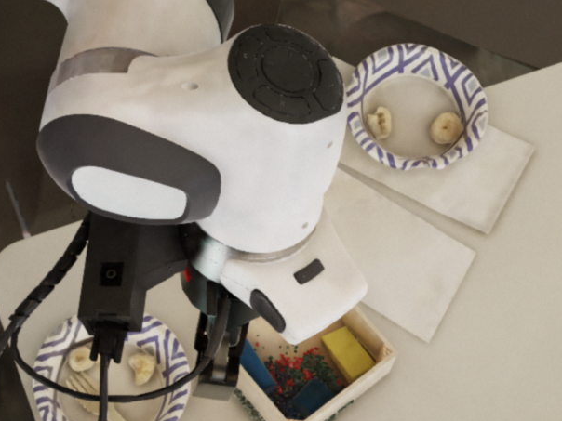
I'd like the distance from the camera to the yellow block @ (354, 364). Answer in feet.

4.9 ft

How far does the surface at (453, 295) lie from the point of view of this shot in feet?

5.2 ft

distance camera the surface at (389, 235)
Answer in feet.

5.2 ft

What is the distance between the camera and the surface at (421, 113) in feet?

5.4 ft

Which has more distance from the camera: the surface at (100, 414) or the surface at (40, 15)?

the surface at (40, 15)

Is the surface at (87, 215) nearer than 2 ft to the camera or not? True or false?

false

